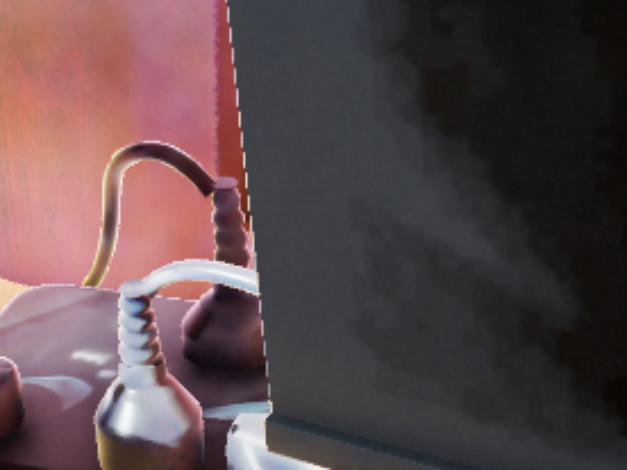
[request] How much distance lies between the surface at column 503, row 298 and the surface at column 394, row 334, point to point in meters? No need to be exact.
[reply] 0.03
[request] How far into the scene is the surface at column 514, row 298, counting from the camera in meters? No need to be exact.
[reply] 0.27
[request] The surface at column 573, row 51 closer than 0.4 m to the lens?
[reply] yes
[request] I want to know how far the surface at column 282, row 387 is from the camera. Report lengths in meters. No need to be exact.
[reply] 0.31
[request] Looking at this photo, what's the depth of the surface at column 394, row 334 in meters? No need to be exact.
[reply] 0.29
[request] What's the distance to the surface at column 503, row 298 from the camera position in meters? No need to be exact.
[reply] 0.27
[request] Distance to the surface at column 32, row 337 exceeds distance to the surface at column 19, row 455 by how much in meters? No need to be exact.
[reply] 0.07
